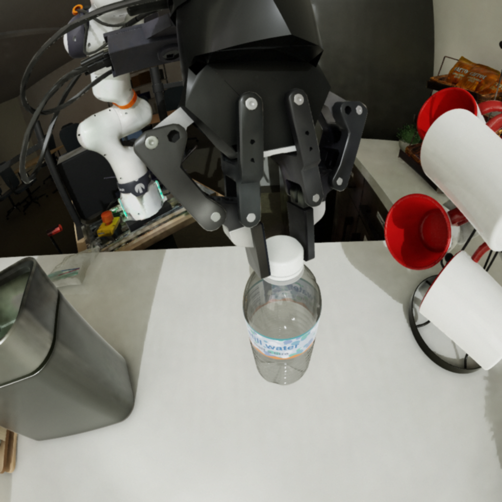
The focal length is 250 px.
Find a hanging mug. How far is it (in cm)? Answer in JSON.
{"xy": [469, 303], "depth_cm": 16.4}
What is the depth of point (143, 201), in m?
0.76
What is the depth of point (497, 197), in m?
0.11
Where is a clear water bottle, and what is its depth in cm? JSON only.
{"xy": [287, 328], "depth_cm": 17.0}
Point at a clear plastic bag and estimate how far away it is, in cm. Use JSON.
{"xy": [75, 267], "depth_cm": 47.2}
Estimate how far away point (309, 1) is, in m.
0.07
